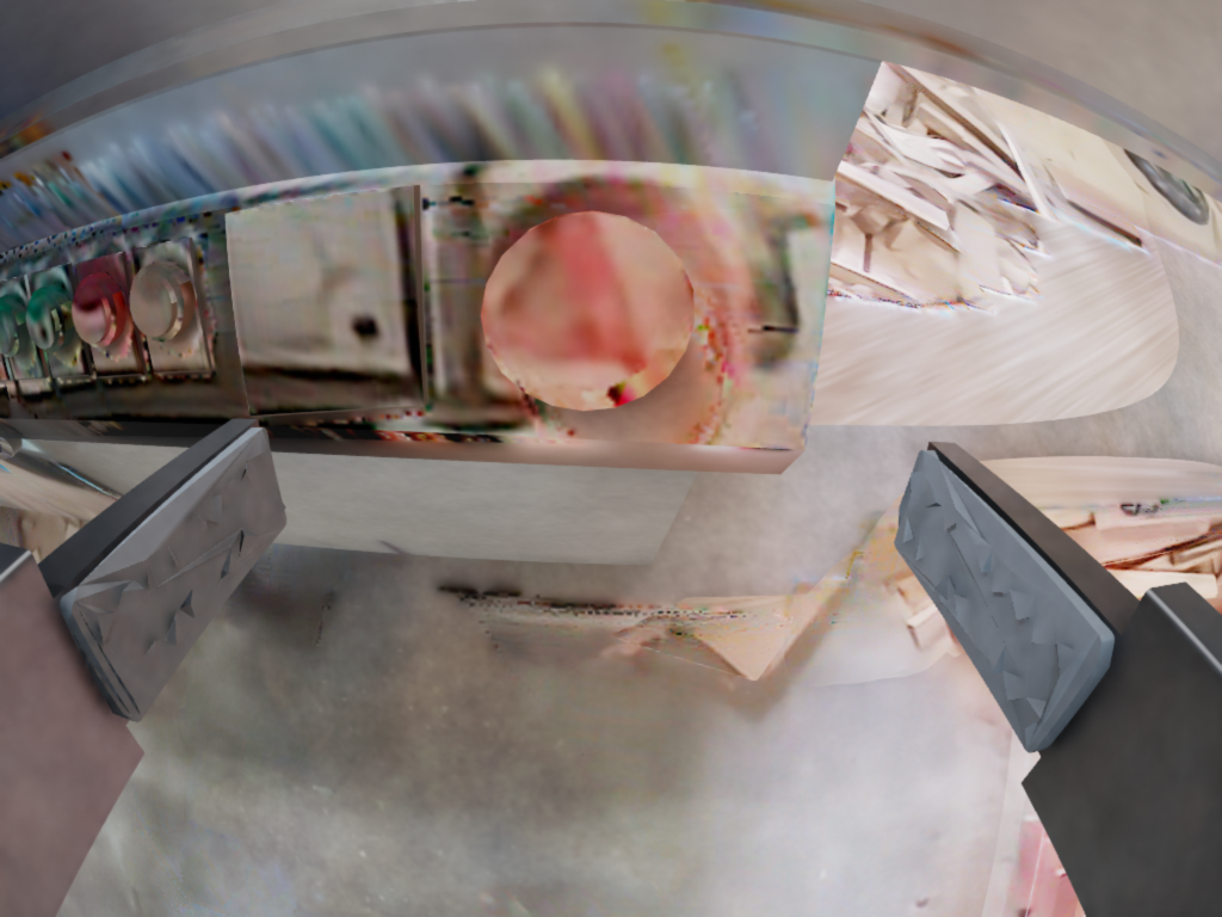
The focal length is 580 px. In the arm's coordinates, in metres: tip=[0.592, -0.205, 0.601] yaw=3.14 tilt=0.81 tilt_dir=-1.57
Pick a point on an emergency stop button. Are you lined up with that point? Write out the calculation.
Emergency stop button: at (598, 290)
Going straight down, the gripper lands at: (593, 654)
Offset right in the image ≈ 0.000 m
Offset up in the image ≈ 0.062 m
Image right, in the arm's axes = (cos(yaw), sin(yaw)) = (cos(3.14), sin(3.14)) = (-1.000, 0.002)
Image up, in the arm's axes = (-sin(yaw), cos(yaw)) = (-0.002, -1.000)
Move = offset right × image right + offset up × image up = 0.000 × (-1.000, 0.002) + 0.062 × (-0.002, -1.000) = (0.000, -0.062) m
New position = tip + move = (0.592, -0.205) + (0.000, -0.062) = (0.592, -0.267) m
Distance to move = √(0.000² + (-0.062)²) = 0.062 m
Lined up (within 0.02 m)? 0.062 ≥ 0.02, so no
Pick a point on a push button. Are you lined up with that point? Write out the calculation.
Push button: at (167, 317)
Going straight down, the gripper lands at: (593, 654)
Offset right in the image ≈ -0.146 m
Offset up in the image ≈ 0.073 m
Image right, in the arm's axes = (cos(yaw), sin(yaw)) = (cos(3.14), sin(3.14)) = (-1.000, 0.002)
Image up, in the arm's axes = (-sin(yaw), cos(yaw)) = (-0.002, -1.000)
Move = offset right × image right + offset up × image up = -0.146 × (-1.000, 0.002) + 0.073 × (-0.002, -1.000) = (0.146, -0.073) m
New position = tip + move = (0.592, -0.205) + (0.146, -0.073) = (0.738, -0.278) m
Distance to move = √(0.146² + (-0.073)²) = 0.163 m
Lined up (within 0.02 m)? 0.163 ≥ 0.02, so no
